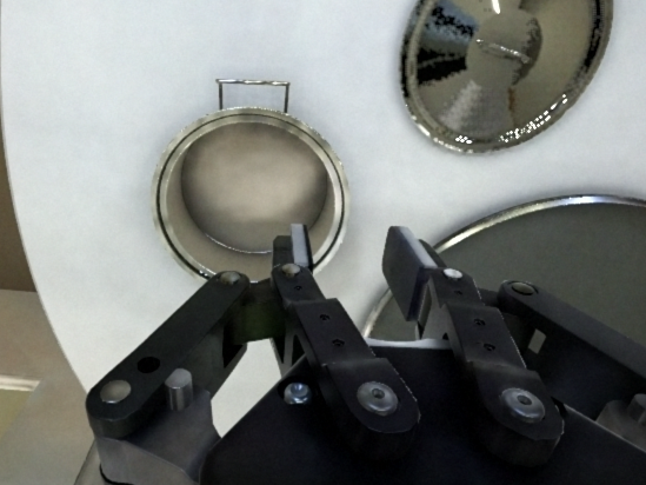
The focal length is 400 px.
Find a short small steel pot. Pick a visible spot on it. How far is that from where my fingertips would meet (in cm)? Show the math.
Where the fingertips would meet: pixel (344, 245), depth ≈ 16.7 cm
Short small steel pot: pixel (268, 186), depth ≈ 23.2 cm
Forward = object depth - fingertip depth = 23.2 - 16.7 = 6.5 cm
Right of the fingertips ≈ -3.1 cm
Down from the fingertips ≈ -3.6 cm
Straight-line distance = √(forward² + right² + down²) = √(6.5² + (-3.1)² + (-3.6)²) = 8.1 cm
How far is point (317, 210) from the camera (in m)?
0.24
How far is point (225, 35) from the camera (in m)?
0.20
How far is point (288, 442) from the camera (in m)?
0.07
